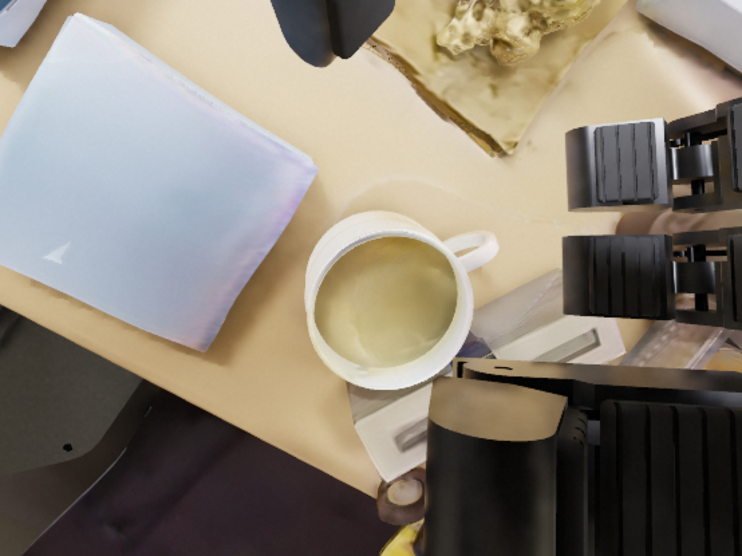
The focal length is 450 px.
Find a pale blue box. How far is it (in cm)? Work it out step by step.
Pixel: (173, 201)
Edges: (76, 298), (197, 85)
Span in the image = sqrt((197 - 76)**2 + (298 - 85)**2) = 245 px
Physical span ~ 12.7 cm
Distance = focal length * physical span / span in the image = 450 * 12.7 / 245 = 23.3 cm
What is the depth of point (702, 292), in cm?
11.7
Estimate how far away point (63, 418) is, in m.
0.60
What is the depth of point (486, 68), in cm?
26.0
